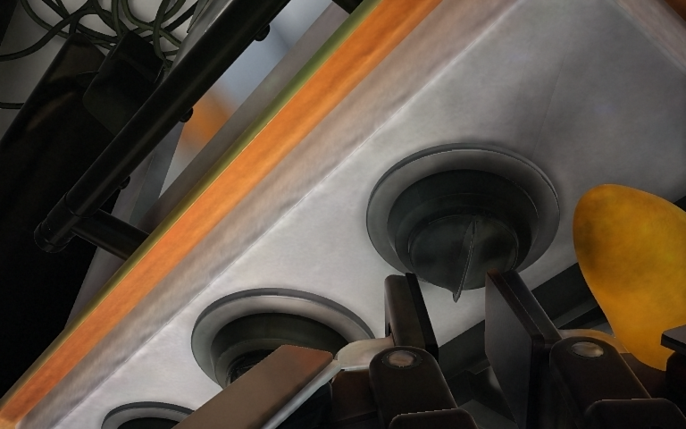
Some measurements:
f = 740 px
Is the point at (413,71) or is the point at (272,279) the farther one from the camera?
The point at (272,279) is the farther one.

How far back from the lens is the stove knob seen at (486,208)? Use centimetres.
Looks like 17.9 cm.

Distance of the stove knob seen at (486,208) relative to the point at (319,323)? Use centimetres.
The distance is about 7.0 cm.

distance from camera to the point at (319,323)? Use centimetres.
I'd estimate 22.4 cm.

